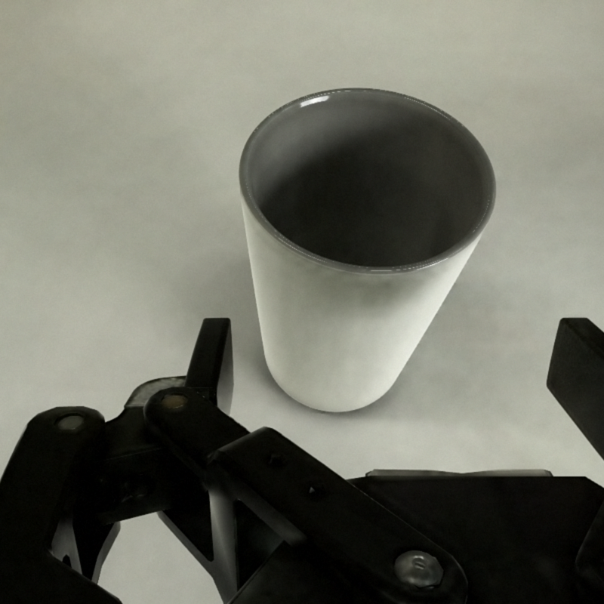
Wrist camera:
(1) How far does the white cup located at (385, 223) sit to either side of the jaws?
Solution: right by 16 mm
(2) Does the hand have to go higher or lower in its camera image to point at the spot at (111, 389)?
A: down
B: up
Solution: A
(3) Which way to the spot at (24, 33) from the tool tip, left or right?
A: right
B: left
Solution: B
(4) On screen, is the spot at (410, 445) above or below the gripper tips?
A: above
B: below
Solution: B
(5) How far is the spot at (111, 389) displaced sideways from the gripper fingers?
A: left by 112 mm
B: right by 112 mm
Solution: A
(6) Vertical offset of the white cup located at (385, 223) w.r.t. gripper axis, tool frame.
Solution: up by 2 mm
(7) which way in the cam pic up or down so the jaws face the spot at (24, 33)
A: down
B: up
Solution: B
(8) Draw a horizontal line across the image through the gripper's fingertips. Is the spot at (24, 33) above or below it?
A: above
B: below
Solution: A
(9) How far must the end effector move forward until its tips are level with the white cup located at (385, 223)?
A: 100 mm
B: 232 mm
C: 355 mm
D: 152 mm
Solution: A
